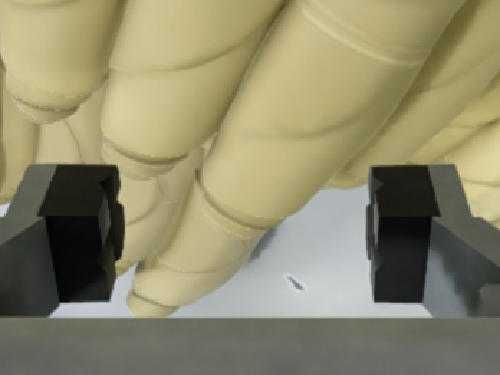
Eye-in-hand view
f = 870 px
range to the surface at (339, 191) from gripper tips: 20.2 cm
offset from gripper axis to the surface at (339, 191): 2.9 cm to the right / 11.6 cm down
